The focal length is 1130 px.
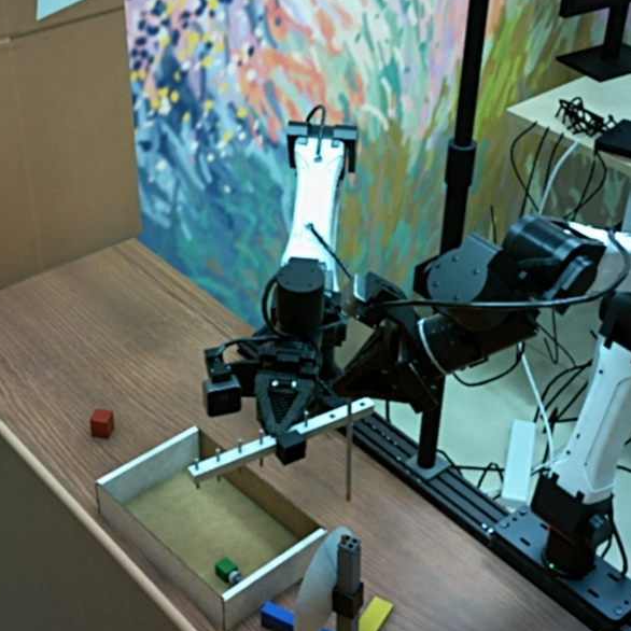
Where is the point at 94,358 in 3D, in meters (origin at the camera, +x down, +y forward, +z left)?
(0.068, 1.815, 0.356)

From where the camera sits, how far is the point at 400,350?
1.063 meters

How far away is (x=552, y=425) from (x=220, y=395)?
167.4 cm

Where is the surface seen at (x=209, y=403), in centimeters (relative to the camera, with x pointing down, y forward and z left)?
(10.0, 128.2, 12.1)

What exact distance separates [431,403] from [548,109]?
169.6cm

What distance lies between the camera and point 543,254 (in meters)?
1.032

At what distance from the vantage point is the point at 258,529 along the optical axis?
151.8 centimetres

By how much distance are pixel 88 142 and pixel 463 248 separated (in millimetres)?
1108

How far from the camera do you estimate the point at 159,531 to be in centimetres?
151.0

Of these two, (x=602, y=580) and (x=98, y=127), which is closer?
(x=602, y=580)

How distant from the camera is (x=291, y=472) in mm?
1614

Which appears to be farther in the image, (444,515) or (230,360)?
(230,360)

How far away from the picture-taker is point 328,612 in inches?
50.69

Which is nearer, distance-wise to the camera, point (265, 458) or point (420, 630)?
point (420, 630)

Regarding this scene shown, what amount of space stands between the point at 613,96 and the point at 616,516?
0.980 metres

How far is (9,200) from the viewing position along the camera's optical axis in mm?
1890

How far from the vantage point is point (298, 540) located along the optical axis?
1.504m
